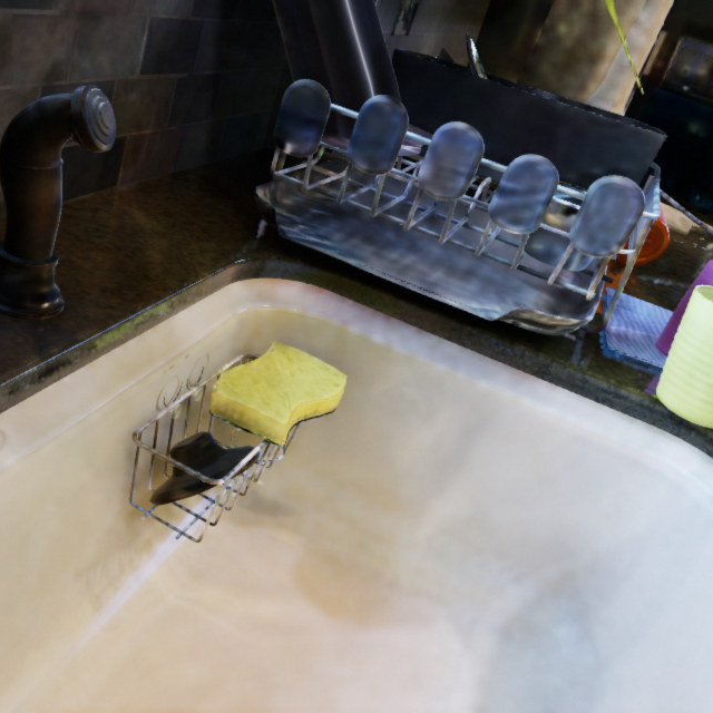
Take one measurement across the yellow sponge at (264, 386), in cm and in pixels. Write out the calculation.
Actual size: about 8.2 cm
Edges: (228, 370), (325, 414)
Apparent size = sqrt((325 - 228)^2 + (414 - 370)^2) = 107 px
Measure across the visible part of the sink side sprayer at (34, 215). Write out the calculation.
Actual size: about 13.0 cm
Edges: (4, 315), (71, 93)
Apparent size = sqrt((71 - 4)^2 + (315 - 93)^2) = 232 px
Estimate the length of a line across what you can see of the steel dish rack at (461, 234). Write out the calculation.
Actual size: about 13.1 cm
Edges: (432, 298), (475, 129)
Apparent size = sqrt((475 - 432)^2 + (298 - 129)^2) = 174 px
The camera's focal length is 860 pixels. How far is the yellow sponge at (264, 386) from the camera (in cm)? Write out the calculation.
Depth = focal length * actual size / apparent size = 860 * 8.2 / 107 = 65.9 cm
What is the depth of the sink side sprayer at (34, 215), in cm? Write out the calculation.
Depth = focal length * actual size / apparent size = 860 * 13.0 / 232 = 48.2 cm
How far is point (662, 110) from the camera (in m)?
1.533
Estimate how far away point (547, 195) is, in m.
0.627
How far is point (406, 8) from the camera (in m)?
1.266
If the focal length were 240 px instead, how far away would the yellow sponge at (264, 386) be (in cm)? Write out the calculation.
Depth = focal length * actual size / apparent size = 240 * 8.2 / 107 = 18.4 cm
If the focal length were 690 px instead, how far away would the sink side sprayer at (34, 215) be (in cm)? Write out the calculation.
Depth = focal length * actual size / apparent size = 690 * 13.0 / 232 = 38.7 cm
